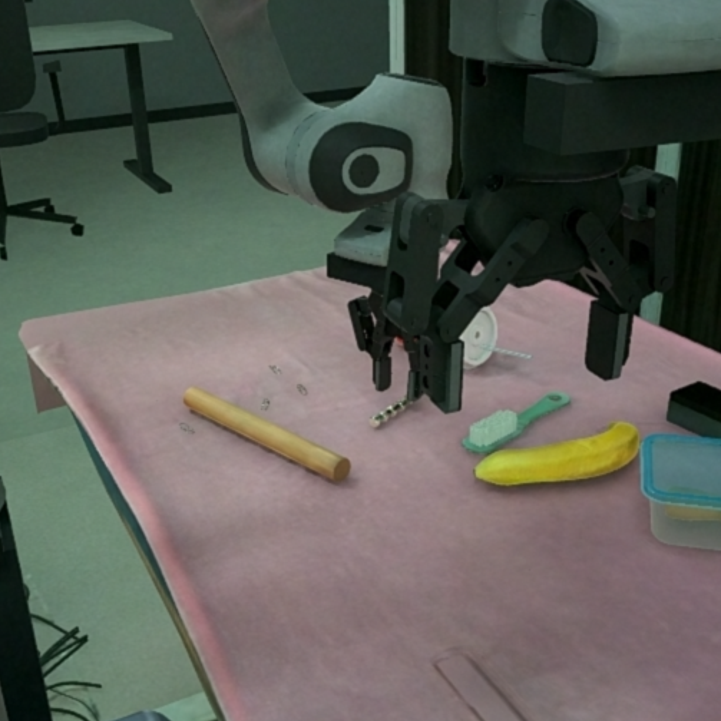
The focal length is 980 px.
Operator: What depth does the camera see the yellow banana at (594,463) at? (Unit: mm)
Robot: 961 millimetres
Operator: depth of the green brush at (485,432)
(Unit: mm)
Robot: 1027 millimetres
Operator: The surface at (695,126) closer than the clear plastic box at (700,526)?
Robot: yep
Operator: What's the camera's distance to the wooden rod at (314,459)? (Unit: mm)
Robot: 989 millimetres
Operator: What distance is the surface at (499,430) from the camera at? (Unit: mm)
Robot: 1040 millimetres
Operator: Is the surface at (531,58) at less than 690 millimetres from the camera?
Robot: yep
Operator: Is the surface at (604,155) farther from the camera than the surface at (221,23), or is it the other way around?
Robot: the surface at (221,23)
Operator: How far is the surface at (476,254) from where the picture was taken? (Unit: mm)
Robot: 456 millimetres
